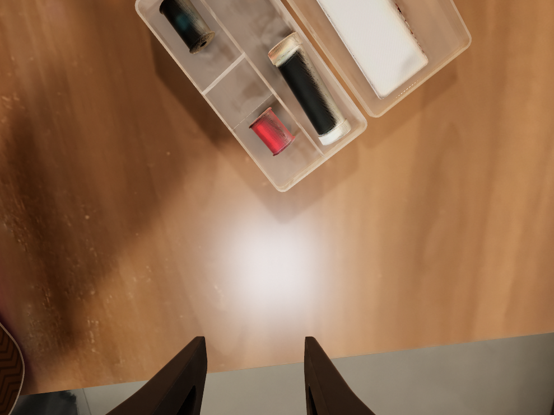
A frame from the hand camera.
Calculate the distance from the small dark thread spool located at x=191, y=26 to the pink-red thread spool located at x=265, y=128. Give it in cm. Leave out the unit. 6.4
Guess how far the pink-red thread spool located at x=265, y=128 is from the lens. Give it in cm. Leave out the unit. 17.6
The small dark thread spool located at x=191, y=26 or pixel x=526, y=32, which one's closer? small dark thread spool located at x=191, y=26
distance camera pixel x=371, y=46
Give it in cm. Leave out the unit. 17.7
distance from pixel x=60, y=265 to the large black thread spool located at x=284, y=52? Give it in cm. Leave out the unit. 19.9
